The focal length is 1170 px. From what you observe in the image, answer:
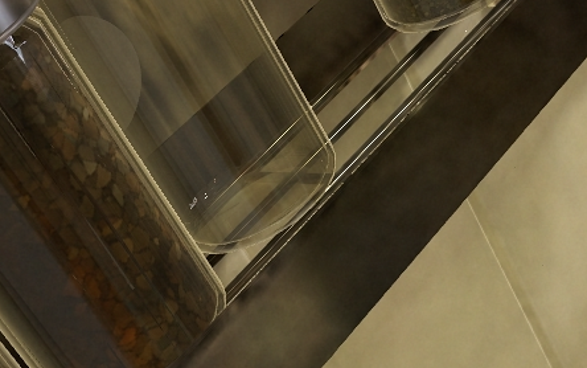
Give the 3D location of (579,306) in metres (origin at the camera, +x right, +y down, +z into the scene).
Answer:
(0.106, 0.045, 0.430)

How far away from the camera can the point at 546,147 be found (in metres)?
0.415

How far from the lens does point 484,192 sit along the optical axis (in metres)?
0.394

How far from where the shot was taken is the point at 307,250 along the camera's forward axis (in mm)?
229

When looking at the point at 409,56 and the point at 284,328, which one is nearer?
the point at 284,328

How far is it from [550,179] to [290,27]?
5.22 inches

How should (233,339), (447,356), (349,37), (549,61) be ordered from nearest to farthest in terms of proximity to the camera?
(233,339), (549,61), (349,37), (447,356)

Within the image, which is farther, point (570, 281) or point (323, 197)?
point (570, 281)

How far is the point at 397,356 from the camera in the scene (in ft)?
1.209

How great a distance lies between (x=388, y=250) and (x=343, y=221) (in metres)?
0.014

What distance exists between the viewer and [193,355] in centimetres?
21.2

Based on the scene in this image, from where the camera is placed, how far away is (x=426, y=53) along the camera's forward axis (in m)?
0.374

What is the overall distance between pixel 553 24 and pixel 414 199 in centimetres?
6.2

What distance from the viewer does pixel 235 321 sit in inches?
8.58

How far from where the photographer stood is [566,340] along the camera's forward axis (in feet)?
1.396

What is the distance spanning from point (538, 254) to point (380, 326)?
8.1 centimetres

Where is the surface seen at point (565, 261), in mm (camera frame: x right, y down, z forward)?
(99, 28, 424)

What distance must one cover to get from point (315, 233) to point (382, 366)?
144 mm

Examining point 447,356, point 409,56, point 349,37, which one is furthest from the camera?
point 447,356

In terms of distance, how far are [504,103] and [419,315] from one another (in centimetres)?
12.5

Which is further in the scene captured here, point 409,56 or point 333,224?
point 409,56

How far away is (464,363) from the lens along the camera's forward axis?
0.389m

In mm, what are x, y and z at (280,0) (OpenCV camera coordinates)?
(-4, -52, 334)
